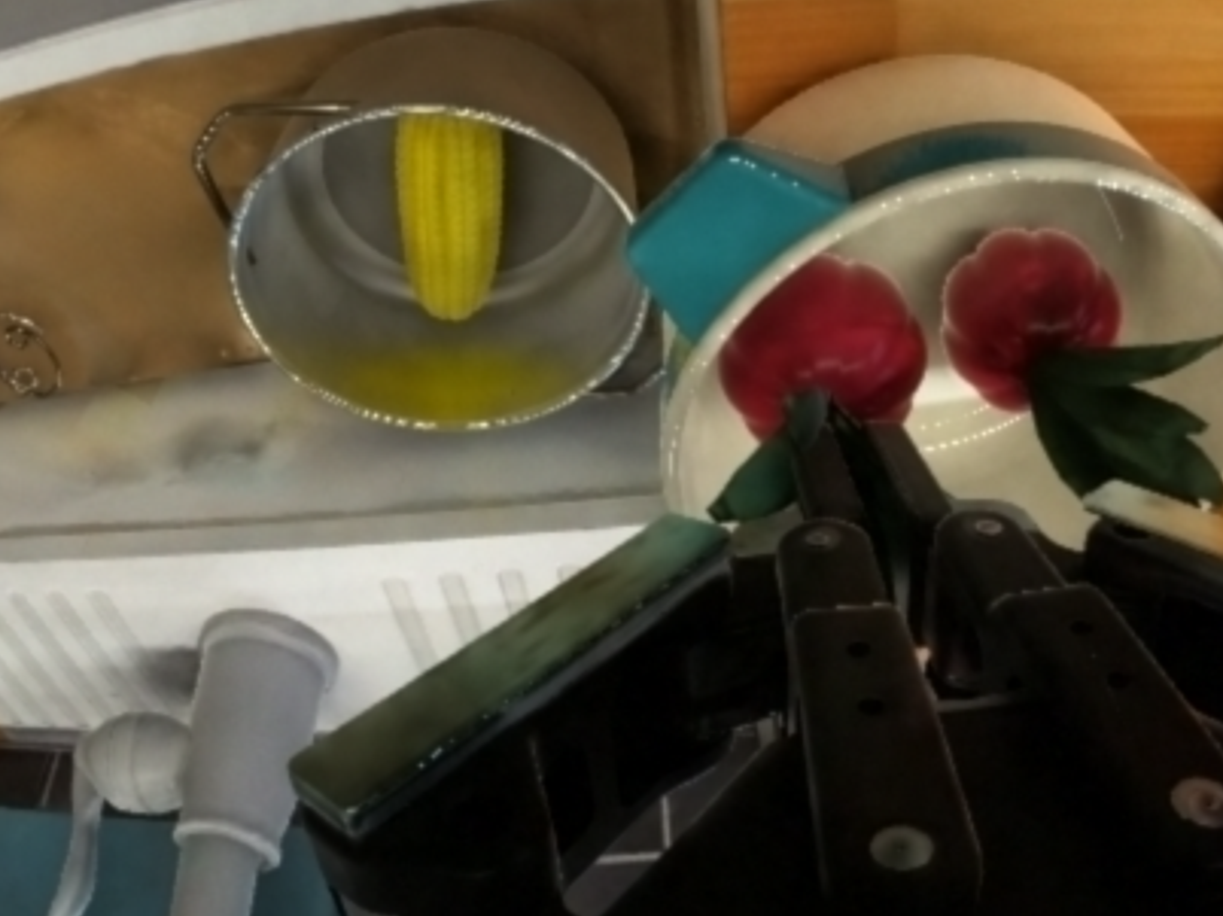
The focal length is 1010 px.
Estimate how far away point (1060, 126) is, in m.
0.16
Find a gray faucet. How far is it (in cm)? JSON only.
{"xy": [241, 671], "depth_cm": 29.1}
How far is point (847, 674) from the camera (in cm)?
9.1
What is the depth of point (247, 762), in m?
0.27
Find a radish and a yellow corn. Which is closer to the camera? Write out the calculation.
Radish: pixel (999, 305), depth ≈ 19.9 cm
Yellow corn: pixel (448, 190), depth ≈ 28.1 cm
Depths: 19.9 < 28.1
Answer: radish
